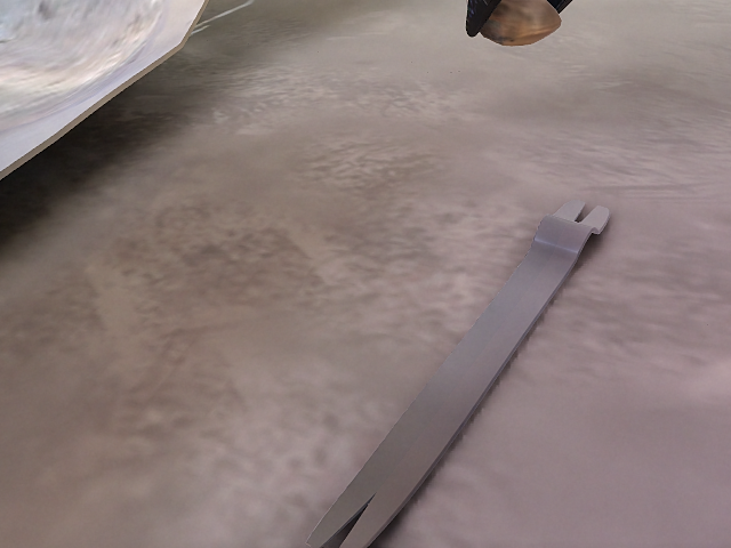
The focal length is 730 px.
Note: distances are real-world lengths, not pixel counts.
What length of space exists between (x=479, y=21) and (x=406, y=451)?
25.7cm

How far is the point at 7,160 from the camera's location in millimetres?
352

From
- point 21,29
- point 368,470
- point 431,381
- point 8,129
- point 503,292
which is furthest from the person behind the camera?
point 21,29

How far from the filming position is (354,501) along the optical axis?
0.22 meters

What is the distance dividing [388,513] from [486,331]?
0.10m

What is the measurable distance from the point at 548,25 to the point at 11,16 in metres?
0.43

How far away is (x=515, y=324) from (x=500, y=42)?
0.640 ft

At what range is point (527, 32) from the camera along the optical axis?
404 mm

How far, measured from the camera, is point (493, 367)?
275 millimetres

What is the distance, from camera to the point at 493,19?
0.40m

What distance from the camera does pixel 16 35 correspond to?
57.8 centimetres

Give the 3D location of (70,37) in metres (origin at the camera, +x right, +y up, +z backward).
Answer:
(-0.224, 0.180, -0.561)

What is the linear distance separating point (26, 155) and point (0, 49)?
25.8 centimetres

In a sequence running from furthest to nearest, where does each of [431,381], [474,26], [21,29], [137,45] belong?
1. [21,29]
2. [137,45]
3. [474,26]
4. [431,381]

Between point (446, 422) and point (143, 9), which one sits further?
point (143, 9)

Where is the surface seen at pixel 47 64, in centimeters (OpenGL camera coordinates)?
(-22.9, 15.1, -53.2)

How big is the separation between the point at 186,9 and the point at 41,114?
122mm

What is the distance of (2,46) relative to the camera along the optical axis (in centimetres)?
55.9

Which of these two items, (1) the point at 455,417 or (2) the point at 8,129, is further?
(2) the point at 8,129

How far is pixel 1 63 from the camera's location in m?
0.53

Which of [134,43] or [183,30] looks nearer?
[183,30]

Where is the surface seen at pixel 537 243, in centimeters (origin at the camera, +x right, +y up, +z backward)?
(8.1, 1.4, -33.9)

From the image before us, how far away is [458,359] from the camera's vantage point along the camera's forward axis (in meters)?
0.28
